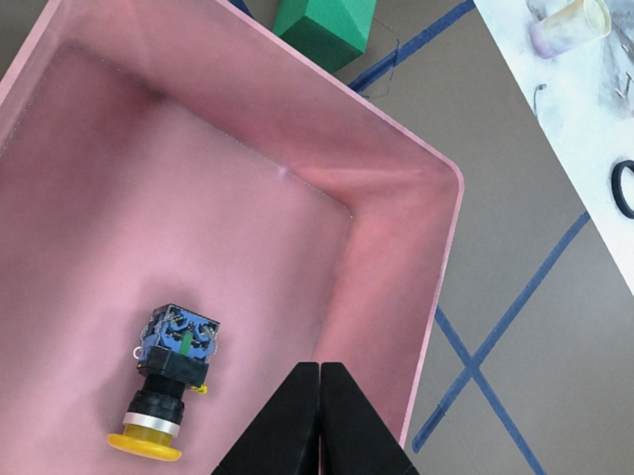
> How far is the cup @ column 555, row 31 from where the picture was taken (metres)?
0.735 metres from the camera.
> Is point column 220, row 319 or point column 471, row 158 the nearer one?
Going with point column 220, row 319.
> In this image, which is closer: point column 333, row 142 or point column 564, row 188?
Point column 333, row 142, I think.
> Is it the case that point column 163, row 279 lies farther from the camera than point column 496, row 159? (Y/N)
N.
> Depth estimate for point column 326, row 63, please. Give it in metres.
Estimated at 0.448 metres.
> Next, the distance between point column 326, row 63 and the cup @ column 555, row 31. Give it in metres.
They're about 0.415 metres apart.
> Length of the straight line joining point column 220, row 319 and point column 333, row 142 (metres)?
About 0.129 metres apart.
